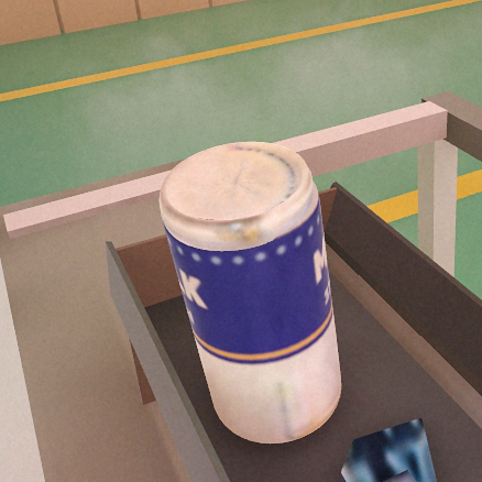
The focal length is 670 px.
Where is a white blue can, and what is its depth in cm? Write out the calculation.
Location: (294, 357)
Opposite edges: (194, 339), (332, 303)
Span in pixels = √((332 − 194)² + (339 − 303)²) = 143 px
True span ≈ 6.3 cm
Depth = focal length × true span ÷ span in pixels = 670 × 6.3 ÷ 143 = 29.5 cm
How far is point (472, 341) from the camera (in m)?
0.328
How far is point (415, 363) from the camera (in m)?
0.356
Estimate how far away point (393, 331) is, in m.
0.376
